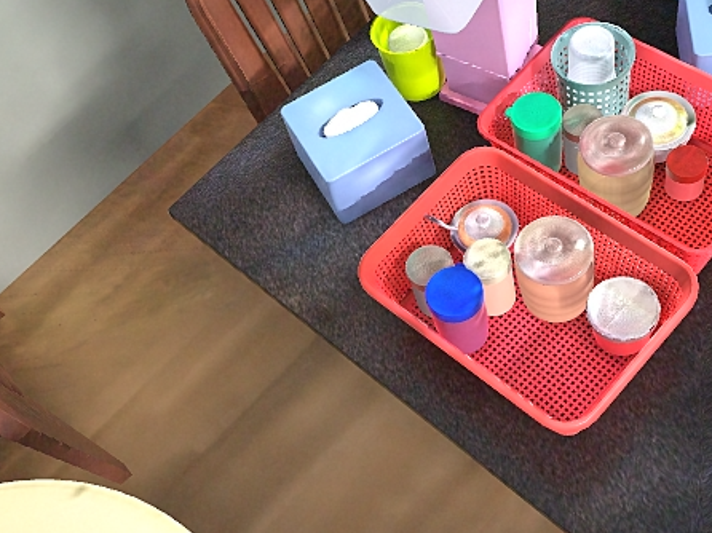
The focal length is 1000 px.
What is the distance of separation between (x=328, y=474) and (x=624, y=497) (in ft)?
2.96

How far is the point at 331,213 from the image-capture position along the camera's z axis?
123.2 centimetres

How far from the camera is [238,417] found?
1910mm

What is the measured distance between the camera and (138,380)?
6.560 ft

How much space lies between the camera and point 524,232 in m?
1.03

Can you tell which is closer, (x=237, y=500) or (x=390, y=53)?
(x=390, y=53)

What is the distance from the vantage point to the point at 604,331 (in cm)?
101.1

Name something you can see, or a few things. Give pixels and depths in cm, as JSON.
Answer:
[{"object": "white lid jar", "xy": [621, 302], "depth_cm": 102.3}, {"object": "pink caddy", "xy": [479, 63], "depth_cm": 117.3}, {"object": "large jar", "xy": [553, 288], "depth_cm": 101.2}, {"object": "blue tissue box", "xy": [364, 120], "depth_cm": 118.1}]

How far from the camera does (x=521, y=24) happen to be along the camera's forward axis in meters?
1.12

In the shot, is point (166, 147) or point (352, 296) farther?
point (166, 147)

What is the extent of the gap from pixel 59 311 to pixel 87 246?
0.16 meters

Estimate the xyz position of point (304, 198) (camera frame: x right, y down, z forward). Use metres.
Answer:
(-0.064, -0.084, 1.252)

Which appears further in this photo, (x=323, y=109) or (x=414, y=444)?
(x=414, y=444)

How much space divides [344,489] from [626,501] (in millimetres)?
881

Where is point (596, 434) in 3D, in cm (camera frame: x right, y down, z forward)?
(24.8, 17.4, 101.8)

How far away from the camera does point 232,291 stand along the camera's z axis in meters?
2.06

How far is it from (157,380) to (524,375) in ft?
3.59

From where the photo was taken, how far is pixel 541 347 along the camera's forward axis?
1078 millimetres
